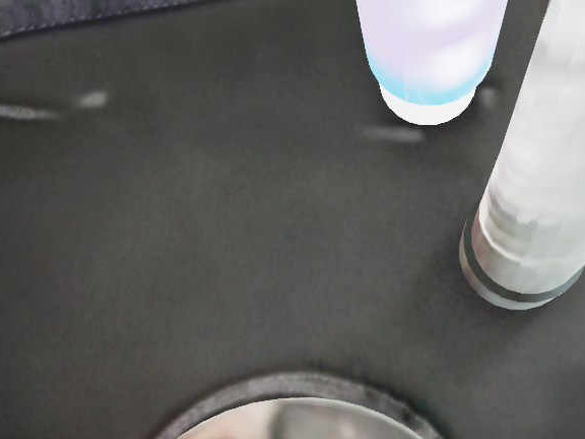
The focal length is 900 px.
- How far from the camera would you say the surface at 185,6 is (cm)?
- Somewhere near 22.5 cm.
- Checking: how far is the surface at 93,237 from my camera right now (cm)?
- It's 21.7 cm away.
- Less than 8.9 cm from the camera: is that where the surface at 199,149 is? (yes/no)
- no
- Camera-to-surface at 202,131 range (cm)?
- I'd estimate 21.8 cm.
